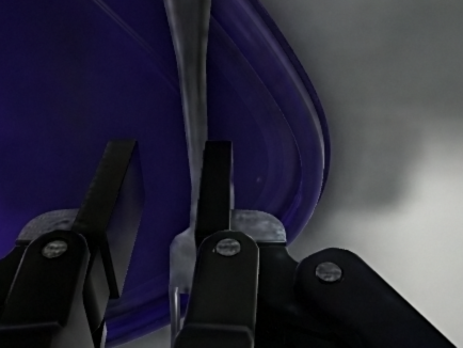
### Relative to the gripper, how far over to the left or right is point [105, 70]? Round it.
Left: 2cm

